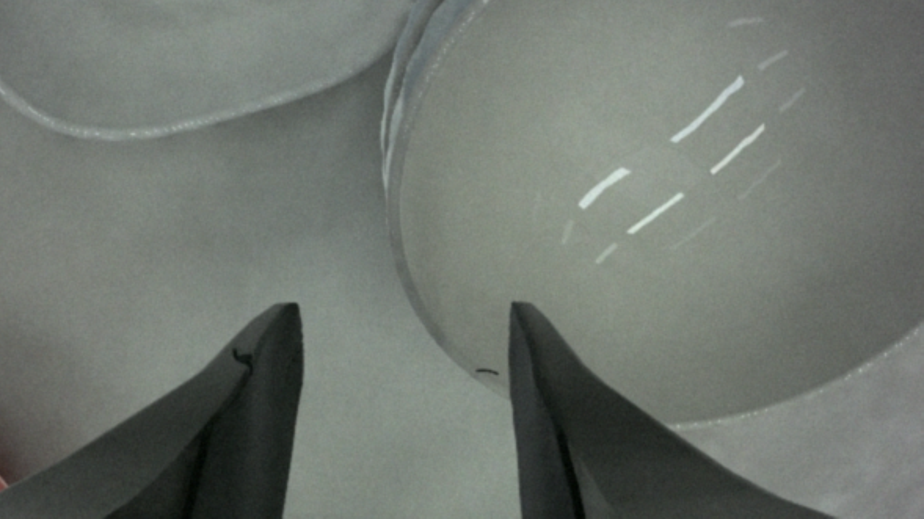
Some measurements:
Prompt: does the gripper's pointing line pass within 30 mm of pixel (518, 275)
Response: no

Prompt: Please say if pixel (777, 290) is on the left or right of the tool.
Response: right

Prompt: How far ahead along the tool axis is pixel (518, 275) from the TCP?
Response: 38 mm

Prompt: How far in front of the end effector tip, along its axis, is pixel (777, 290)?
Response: 34 mm

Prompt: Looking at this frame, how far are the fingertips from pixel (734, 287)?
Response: 104 mm

